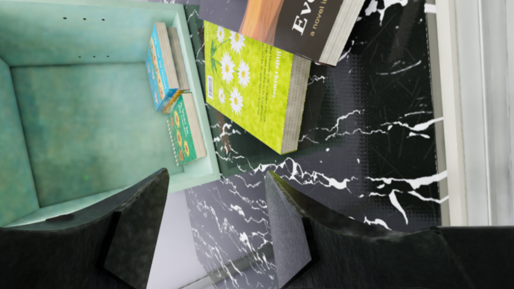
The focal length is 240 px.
Question: Point 162,75 is on the left or the right of the end effector?
Answer: left

Question: Point 506,28 is on the left or the right of the end effector?
Answer: right

Question: Point 259,147 is on the left or the right of the end effector?
Answer: right

Question: how far in front of the tool tip is point 259,147, along the approach
(Unit: m) Leave out the unit.
Answer: 0.117

